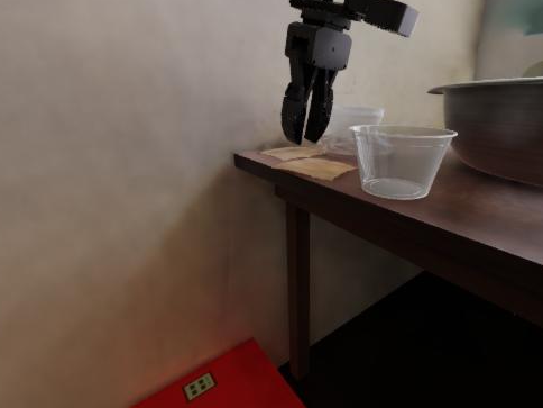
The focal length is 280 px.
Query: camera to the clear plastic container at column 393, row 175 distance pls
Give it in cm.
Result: 32.5 centimetres.
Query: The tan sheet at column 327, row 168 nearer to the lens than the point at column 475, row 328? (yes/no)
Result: Yes.
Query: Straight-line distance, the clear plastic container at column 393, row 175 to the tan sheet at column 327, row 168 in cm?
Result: 18.5 centimetres.
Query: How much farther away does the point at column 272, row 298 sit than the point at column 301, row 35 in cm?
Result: 51.0 centimetres.
